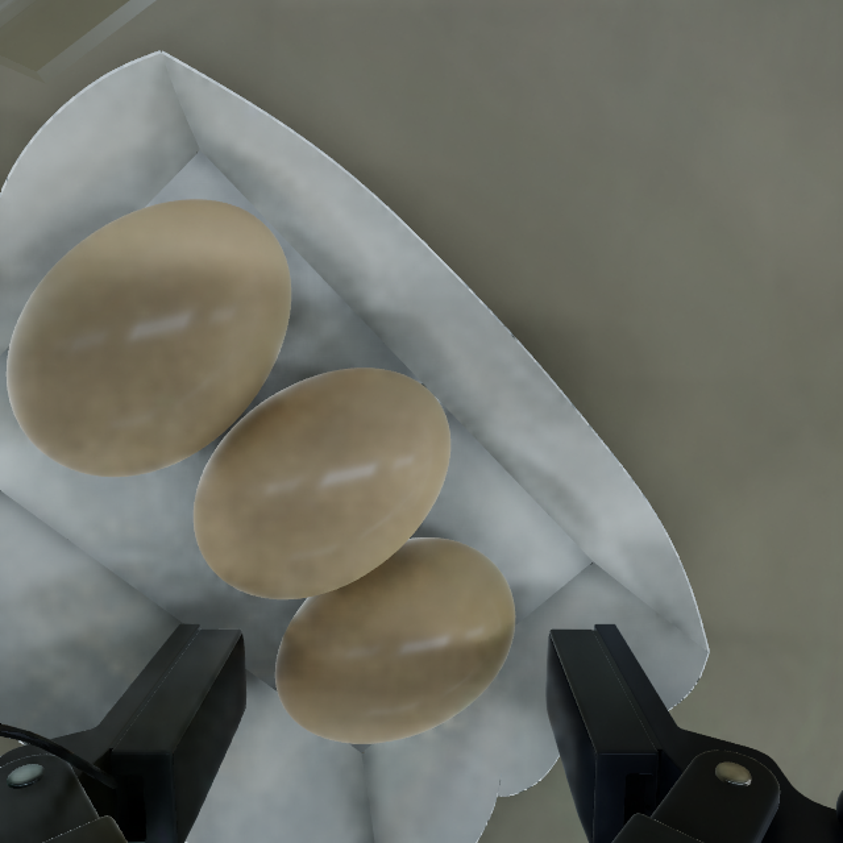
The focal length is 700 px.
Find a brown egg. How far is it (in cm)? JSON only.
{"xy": [345, 668], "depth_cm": 14.5}
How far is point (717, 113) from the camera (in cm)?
15.6
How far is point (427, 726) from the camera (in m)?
0.152
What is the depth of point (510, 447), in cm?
16.4
